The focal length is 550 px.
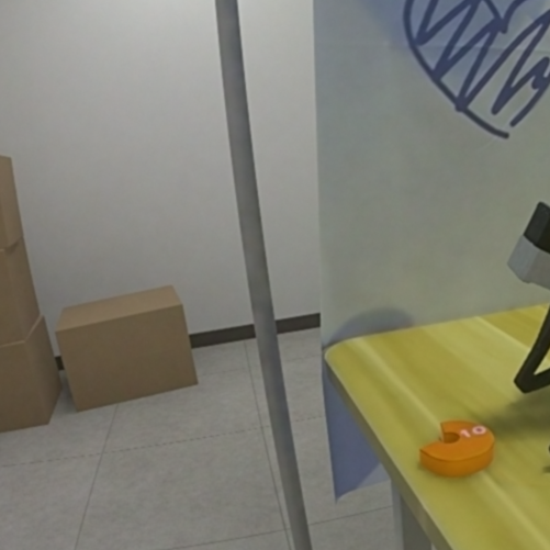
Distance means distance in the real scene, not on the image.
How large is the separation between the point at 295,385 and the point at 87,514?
1.027m

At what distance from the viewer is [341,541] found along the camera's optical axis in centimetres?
126.7

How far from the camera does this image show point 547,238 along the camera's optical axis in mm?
283

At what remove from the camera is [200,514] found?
1.466 meters

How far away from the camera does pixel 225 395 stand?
7.367 ft

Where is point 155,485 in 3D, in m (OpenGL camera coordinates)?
(-0.393, -0.659, -1.640)

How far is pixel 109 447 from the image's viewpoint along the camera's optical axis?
192.4 centimetres

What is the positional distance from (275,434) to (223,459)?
3.929 ft

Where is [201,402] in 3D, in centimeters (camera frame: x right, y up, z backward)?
(-30.8, -51.7, -221.3)

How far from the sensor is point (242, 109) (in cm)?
55.8

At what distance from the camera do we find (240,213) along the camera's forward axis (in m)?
0.584

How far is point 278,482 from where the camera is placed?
1.576 metres

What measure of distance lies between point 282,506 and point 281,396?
967 millimetres

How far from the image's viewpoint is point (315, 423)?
190.8cm

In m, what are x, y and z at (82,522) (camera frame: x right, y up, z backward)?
(-0.595, -0.723, -1.478)

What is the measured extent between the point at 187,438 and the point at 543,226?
181.5cm
